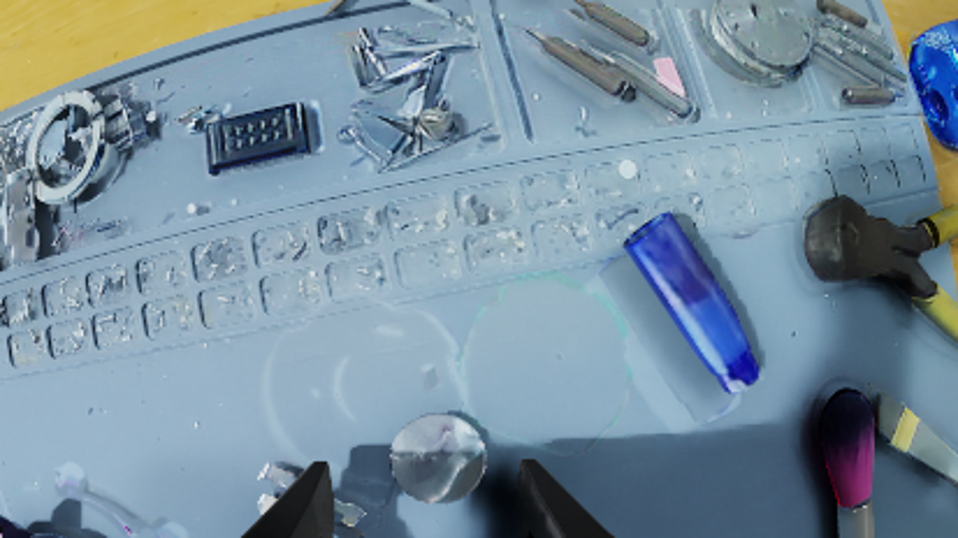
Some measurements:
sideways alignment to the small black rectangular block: left: 4.2 centimeters
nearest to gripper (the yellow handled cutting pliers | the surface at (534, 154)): the surface at (534, 154)
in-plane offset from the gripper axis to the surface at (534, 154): right: 2.4 centimeters; up: 5.8 centimeters
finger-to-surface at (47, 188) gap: 11.2 centimeters
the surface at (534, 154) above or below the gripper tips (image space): above
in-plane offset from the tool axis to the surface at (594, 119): right: 3.9 centimeters; up: 6.6 centimeters
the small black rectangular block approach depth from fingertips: 3.6 centimeters
